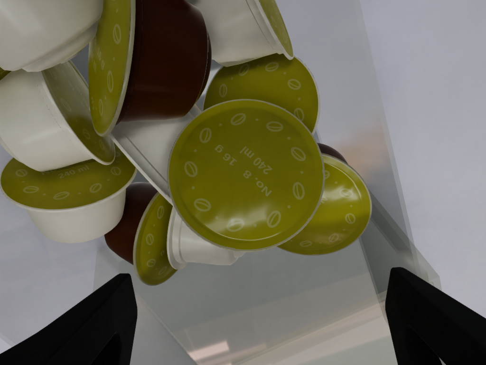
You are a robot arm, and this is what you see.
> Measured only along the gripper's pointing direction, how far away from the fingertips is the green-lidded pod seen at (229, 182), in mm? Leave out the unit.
45
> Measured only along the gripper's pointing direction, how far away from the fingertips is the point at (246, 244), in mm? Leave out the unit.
33
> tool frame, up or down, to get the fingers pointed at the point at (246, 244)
down
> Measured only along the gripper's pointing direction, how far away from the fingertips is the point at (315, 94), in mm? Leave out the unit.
92
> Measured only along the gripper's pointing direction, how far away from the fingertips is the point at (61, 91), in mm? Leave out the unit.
70
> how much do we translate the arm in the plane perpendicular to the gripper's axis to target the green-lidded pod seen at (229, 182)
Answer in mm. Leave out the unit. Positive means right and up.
(-9, +7)
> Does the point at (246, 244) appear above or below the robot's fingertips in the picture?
above
